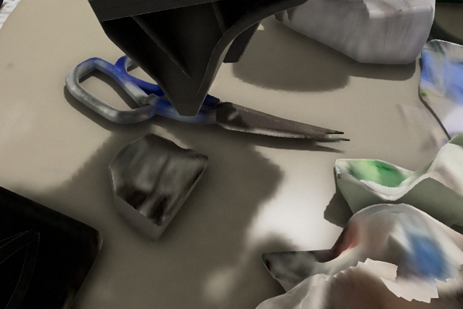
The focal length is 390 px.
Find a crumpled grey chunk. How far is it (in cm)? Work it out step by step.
Location: (148, 173)
Edge pixels: (121, 218), (175, 143)
Apparent span = √((175 − 121)² + (218 − 143)²) = 92 px
Real span ≈ 5.1 cm
Depth = focal length × real span / apparent span = 390 × 5.1 / 92 = 21.6 cm
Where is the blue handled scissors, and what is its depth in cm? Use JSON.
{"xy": [250, 118], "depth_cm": 25.0}
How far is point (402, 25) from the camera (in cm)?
27.1
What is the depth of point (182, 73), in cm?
20.3
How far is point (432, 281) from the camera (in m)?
0.145
